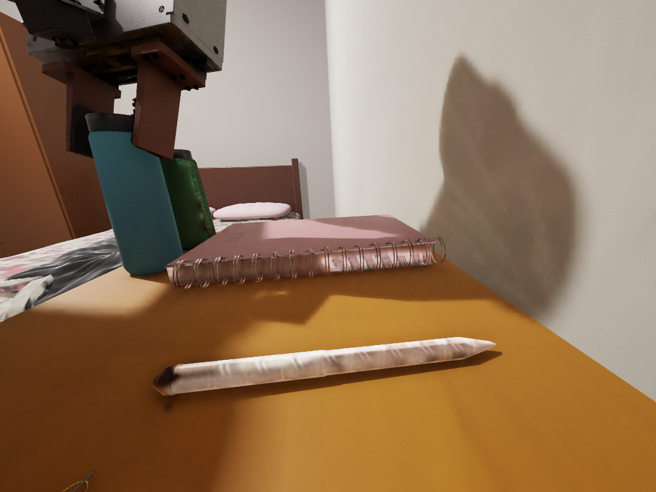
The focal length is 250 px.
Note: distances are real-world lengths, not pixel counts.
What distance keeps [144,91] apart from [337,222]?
19.6cm

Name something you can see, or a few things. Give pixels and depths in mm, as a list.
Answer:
- pink spiral notebook (265, 257): 188 mm
- white pen (456, 345): 96 mm
- blue thread spool (131, 219): 209 mm

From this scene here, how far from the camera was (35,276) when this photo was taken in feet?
3.179

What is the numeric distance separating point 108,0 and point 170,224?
0.521 feet

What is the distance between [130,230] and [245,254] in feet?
0.306

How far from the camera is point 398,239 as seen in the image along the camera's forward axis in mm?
204

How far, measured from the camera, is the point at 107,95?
0.234 metres

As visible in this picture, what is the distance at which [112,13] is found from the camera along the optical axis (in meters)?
0.188

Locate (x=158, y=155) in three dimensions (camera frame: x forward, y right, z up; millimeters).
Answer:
(208, -129, 70)

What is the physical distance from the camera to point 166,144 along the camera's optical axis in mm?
208

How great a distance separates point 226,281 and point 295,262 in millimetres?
52

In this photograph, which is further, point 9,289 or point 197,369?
point 9,289

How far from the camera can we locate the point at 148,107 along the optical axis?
193mm

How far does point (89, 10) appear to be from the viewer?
0.594 feet

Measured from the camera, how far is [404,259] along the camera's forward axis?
19.8cm

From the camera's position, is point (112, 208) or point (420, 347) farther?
point (112, 208)

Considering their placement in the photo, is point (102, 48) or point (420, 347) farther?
point (102, 48)

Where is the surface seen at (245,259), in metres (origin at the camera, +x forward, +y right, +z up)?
(0.188, -0.058, -0.010)
